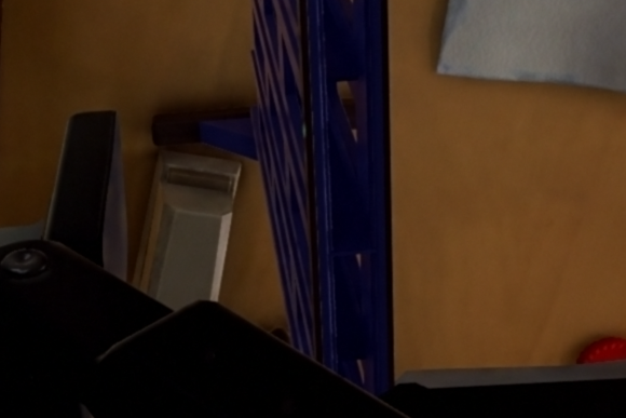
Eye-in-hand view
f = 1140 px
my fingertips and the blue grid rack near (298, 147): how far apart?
I estimate 9.3cm.
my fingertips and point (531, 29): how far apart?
I estimate 32.4cm.
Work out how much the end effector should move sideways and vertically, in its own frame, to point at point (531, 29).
Go 11.5cm to the right and 9.7cm down.
